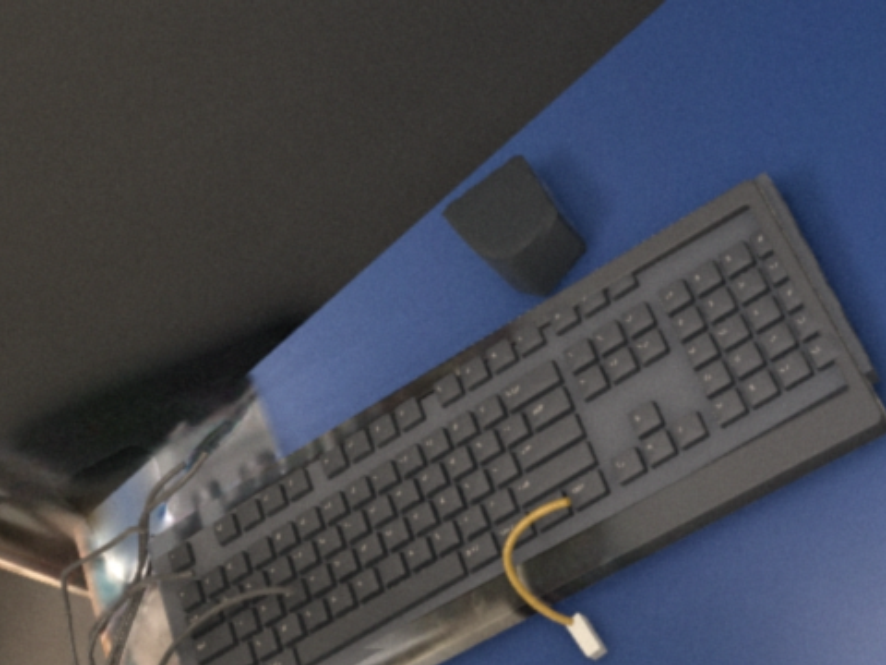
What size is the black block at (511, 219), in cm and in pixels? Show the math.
Real size: about 7.8 cm
Edges: (480, 182), (562, 278)
Apparent size = sqrt((562 - 480)^2 + (278 - 182)^2) = 126 px
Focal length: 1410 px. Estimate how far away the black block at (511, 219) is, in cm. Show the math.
Depth = focal length * real size / apparent size = 1410 * 7.8 / 126 = 87.3 cm
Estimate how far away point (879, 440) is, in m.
0.707
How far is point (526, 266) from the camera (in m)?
0.827
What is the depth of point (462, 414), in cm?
81.3
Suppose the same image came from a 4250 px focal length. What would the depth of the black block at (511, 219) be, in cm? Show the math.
Depth = focal length * real size / apparent size = 4250 * 7.8 / 126 = 263.1 cm
